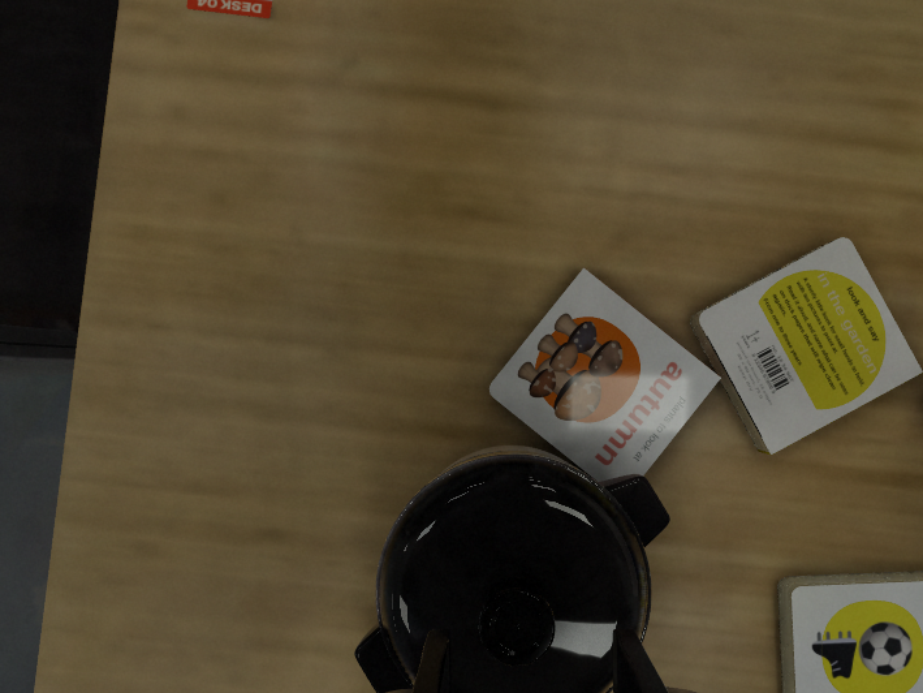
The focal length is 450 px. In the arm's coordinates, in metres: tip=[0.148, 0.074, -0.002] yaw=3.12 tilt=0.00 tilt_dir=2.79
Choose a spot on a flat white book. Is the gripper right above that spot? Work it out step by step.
Flat white book: pixel (626, 407)
Where the gripper would land: (526, 611)
Error right in the image ≈ 0.062 m
Error up in the image ≈ 0.076 m
Image right, in the arm's axes = (cos(yaw), sin(yaw)) = (cos(3.12), sin(3.12)) = (-1.000, 0.022)
Image up, in the arm's axes = (-sin(yaw), cos(yaw)) = (-0.022, -1.000)
Move = error right × image right + error up × image up = 0.062 × (-1.000, 0.022) + 0.076 × (-0.022, -1.000) = (-0.064, -0.075) m
Target = tip + move = (0.148, 0.074) + (-0.064, -0.075) = (0.084, -0.001) m
Distance to move = √((-0.064)² + (-0.075)²) = 0.099 m
Lined up (within 0.02 m)? 0.099 ≥ 0.02, so no
